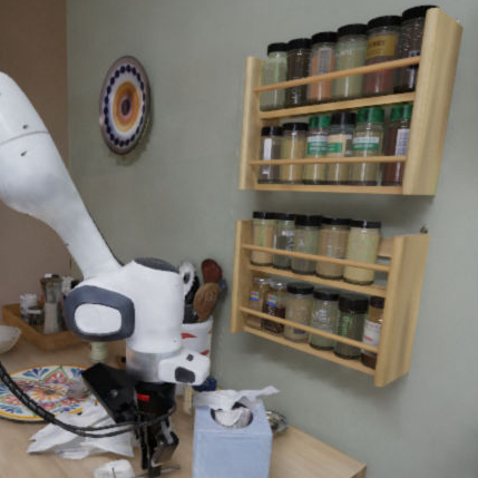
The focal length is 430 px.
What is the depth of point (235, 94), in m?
0.927
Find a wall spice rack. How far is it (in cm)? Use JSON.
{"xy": [433, 120], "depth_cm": 59.7}
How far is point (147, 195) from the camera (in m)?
1.213
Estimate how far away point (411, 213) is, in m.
0.682
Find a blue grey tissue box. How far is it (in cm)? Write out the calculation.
Position in the image: (232, 466)
Edge pixels: (192, 451), (270, 456)
Apparent size = sqrt((270 - 192)^2 + (456 - 451)^2) = 78 px
Actual size: about 11.5 cm
Distance = focal length * actual size / apparent size = 430 * 11.5 / 78 = 63.4 cm
